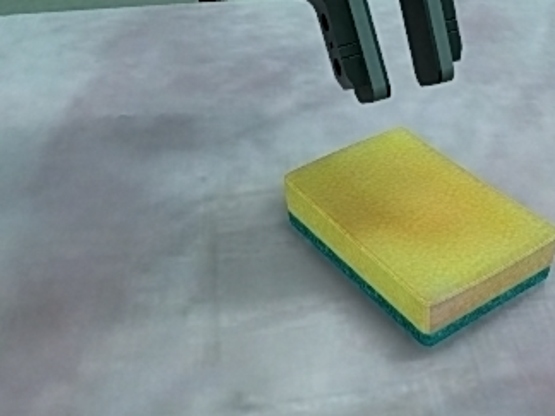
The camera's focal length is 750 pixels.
**How much depth separates the spot at pixel <360, 24> from the spot at pixel <353, 209>? Answer in centimetres.**
About 4.8 centimetres

**From the camera, how far is the yellow sponge at pixel <442, 235>? Answer in centimetres.**
About 29.4 centimetres

**How far does the spot at pixel <494, 211> lie from the point of view of this shot? Answer in centimetres.**
About 30.2 centimetres

